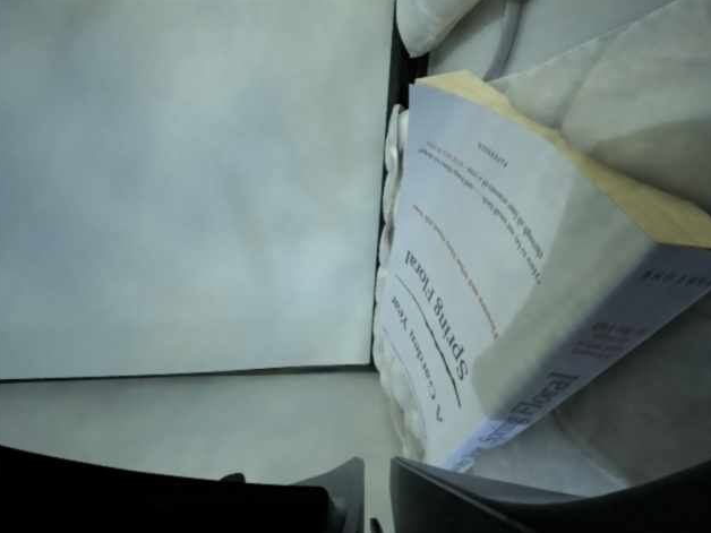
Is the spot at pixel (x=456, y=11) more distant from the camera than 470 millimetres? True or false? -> False.
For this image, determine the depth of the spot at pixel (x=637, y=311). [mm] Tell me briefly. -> The distance from the camera to the spot at pixel (x=637, y=311) is 65 millimetres.
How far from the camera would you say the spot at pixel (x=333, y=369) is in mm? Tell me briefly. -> Relative to the camera, the spot at pixel (x=333, y=369) sits at a depth of 591 millimetres.
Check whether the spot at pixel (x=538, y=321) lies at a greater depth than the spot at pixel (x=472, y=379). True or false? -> False.
